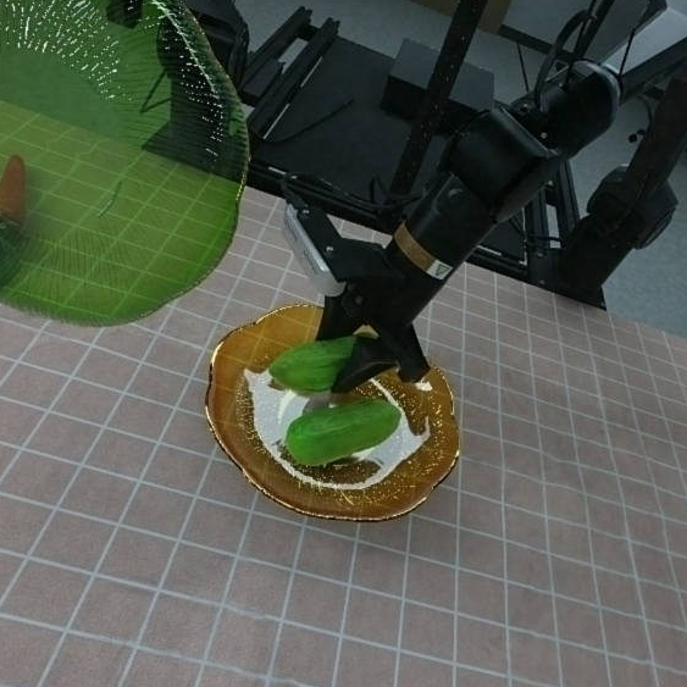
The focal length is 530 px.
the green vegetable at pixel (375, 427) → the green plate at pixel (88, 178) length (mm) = 298
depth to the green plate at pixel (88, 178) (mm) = 351
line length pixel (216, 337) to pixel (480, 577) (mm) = 350
